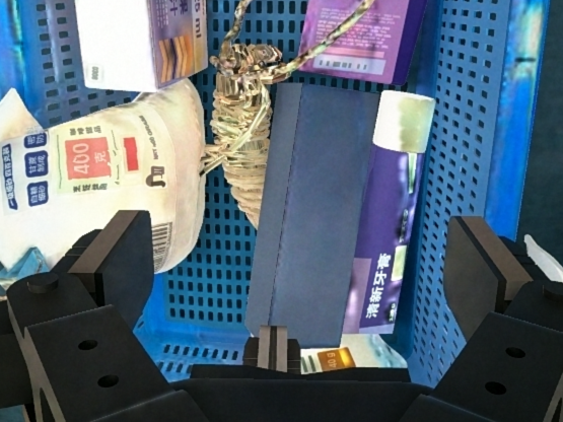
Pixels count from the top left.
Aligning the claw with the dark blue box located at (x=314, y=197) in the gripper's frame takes 0.010 metres to the right and 0.055 metres down.
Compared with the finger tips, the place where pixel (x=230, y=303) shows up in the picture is lower.
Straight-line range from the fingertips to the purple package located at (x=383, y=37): 0.215 metres.
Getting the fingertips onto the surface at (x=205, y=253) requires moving 0.068 metres to the left, 0.123 metres down and 0.266 metres forward.
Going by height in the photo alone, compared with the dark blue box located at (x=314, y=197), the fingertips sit lower.
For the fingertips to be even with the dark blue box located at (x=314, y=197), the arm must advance 0.195 metres.
